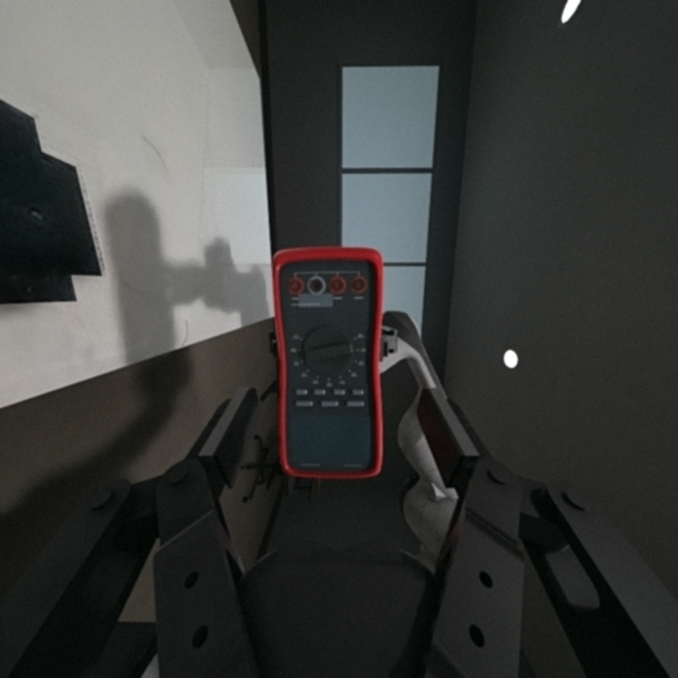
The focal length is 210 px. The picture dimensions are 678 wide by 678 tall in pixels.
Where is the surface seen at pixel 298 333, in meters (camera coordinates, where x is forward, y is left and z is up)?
(0.166, 0.032, 0.005)

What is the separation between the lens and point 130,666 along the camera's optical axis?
35.1cm

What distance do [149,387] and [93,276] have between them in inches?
47.76

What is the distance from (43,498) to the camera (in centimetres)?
72.2

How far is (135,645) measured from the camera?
1.221ft

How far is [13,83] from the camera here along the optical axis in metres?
0.17

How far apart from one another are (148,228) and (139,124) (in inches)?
5.10

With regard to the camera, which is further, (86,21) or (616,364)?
(616,364)

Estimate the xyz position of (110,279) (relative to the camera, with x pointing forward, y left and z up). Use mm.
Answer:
(241, 263, 69)

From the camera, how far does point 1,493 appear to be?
63.2cm

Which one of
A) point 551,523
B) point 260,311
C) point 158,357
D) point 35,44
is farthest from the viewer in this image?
point 158,357

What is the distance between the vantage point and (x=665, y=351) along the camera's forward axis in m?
1.05

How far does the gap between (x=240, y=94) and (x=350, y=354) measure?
2.629 ft

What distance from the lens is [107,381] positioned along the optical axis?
91.7 centimetres

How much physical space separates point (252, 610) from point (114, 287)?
1.107 feet

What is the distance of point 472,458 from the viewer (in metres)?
0.07

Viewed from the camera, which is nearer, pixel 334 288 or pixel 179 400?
pixel 334 288

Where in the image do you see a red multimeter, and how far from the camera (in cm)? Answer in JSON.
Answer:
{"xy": [338, 388], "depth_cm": 17.1}
